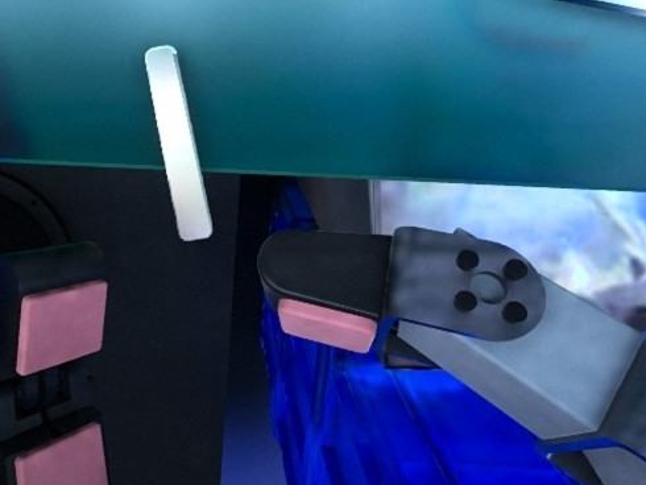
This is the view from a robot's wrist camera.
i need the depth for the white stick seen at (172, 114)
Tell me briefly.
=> The camera is 164 millimetres from the white stick seen at (172, 114).
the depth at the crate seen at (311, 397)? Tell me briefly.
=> Around 638 millimetres.
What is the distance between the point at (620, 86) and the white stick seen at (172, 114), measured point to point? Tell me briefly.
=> Just about 144 millimetres.
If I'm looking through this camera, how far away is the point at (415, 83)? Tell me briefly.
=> Depth: 182 millimetres.
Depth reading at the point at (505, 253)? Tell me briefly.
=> The point at (505, 253) sits about 120 millimetres away.
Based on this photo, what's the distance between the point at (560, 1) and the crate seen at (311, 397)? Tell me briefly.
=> It's about 524 millimetres.
